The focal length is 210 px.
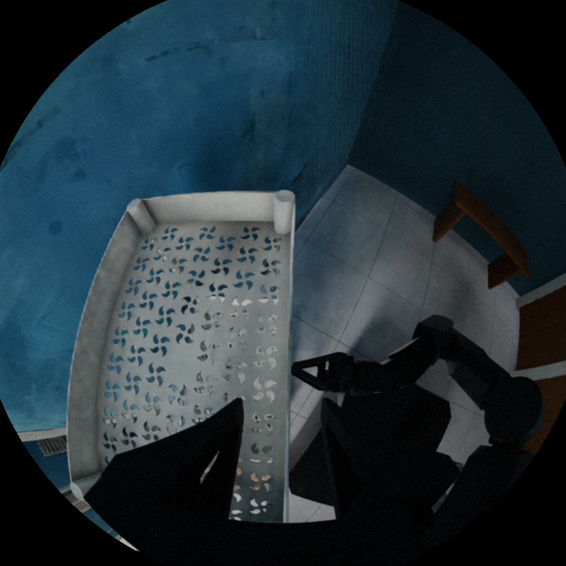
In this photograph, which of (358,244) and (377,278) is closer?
(377,278)

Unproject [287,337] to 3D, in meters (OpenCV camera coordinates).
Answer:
(0.004, 0.045, 0.170)

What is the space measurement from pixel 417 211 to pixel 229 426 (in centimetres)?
178.8

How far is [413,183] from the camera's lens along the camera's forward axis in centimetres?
128.2

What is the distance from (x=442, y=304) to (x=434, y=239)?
1.616 feet

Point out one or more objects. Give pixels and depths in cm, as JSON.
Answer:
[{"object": "white perforated shelf", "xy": [120, 250], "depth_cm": 17.8}]

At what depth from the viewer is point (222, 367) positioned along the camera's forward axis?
15.9cm

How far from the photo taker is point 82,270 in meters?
0.185

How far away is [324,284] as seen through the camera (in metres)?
1.074

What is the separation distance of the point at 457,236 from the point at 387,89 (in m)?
1.275

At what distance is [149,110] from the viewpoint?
0.154 m

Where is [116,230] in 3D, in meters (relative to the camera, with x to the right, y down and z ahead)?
(-0.174, -0.055, 0.167)

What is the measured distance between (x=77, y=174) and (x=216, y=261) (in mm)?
430

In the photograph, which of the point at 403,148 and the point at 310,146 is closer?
the point at 310,146

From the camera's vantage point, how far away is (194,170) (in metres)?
0.297

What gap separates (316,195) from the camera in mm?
1188

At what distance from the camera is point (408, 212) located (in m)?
1.342

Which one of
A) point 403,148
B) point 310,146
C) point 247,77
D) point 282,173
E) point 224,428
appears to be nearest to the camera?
point 224,428
